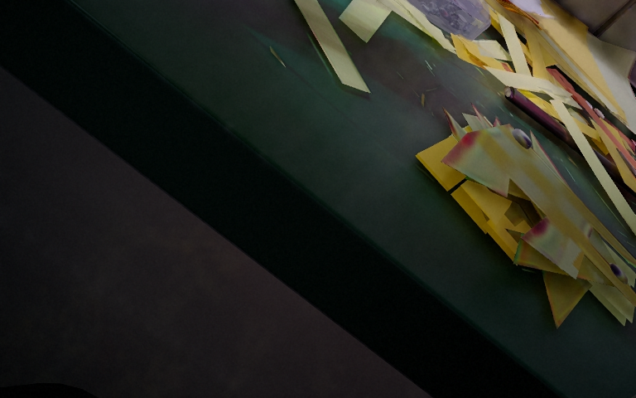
The pale yellow strip at (x=343, y=59) or the long orange paper strip at (x=590, y=110): which one is farther away from the camera?
Answer:
The long orange paper strip.
which one is more distant pixel (x=301, y=338) or pixel (x=544, y=177)
Answer:
Pixel (x=301, y=338).
How far is pixel (x=1, y=306) from where the picture was taken, in cm?
Answer:
98 centimeters.
In this picture, how far from the camera is the yellow woven fish at (x=488, y=164), in cm?
Answer:
29 centimeters.
How far back from the lens is pixel (x=620, y=157), in cm?
Answer:
47 centimeters.
Based on this photo, what's the distance between the yellow woven fish at (x=488, y=164) and the long orange paper strip at (x=590, y=110), in cm?
Answer:
28 centimeters.
Estimate the camera's range to pixel (x=291, y=375). I need it in cm.
Answer:
126 centimeters.
